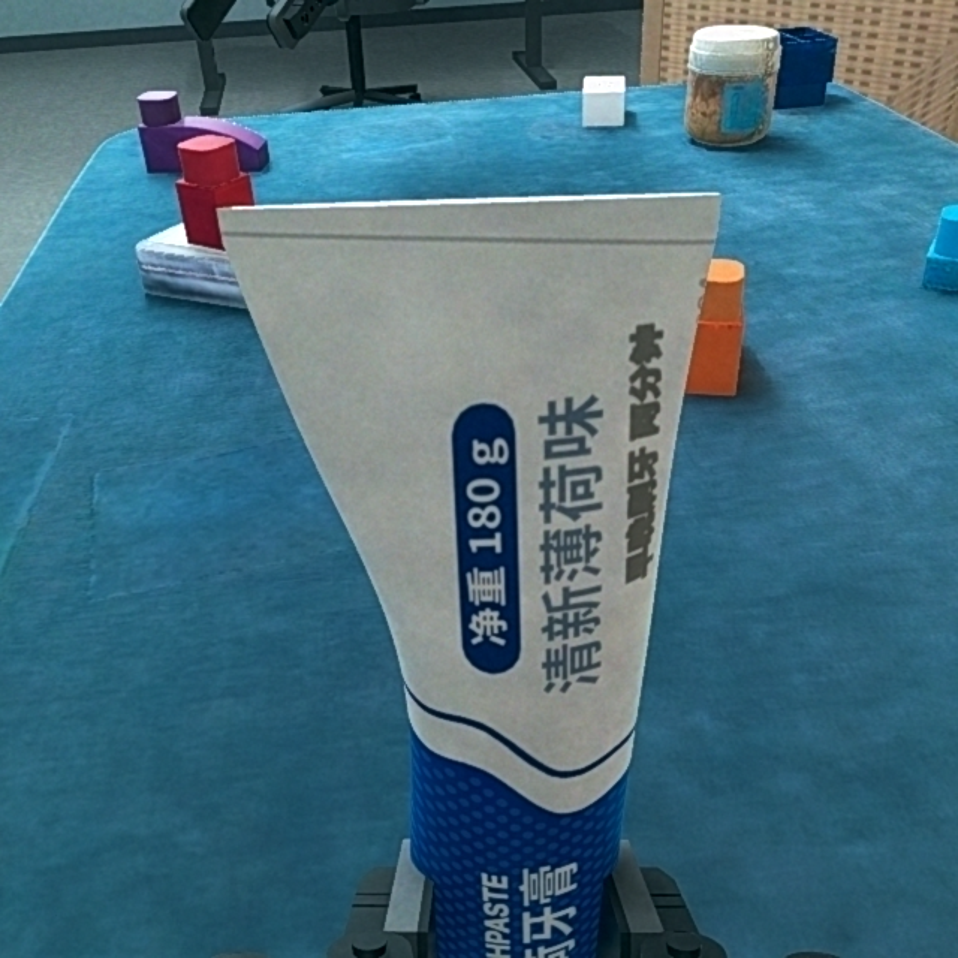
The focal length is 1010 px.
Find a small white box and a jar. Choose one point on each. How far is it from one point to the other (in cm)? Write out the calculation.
Small white box: at (596, 98), depth ~ 88.3 cm
Jar: at (728, 120), depth ~ 80.9 cm
Gap in the image plane ~ 10.7 cm
Depth gap = 88.3 - 80.9 = 7.4 cm
Total distance = sqrt(gap in the image plane**2 + depth gap**2) = sqrt(10.7**2 + 7.4**2) = 13.0 cm
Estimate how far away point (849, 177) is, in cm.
75.4
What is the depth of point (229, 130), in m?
0.814
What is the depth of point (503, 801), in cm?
14.9
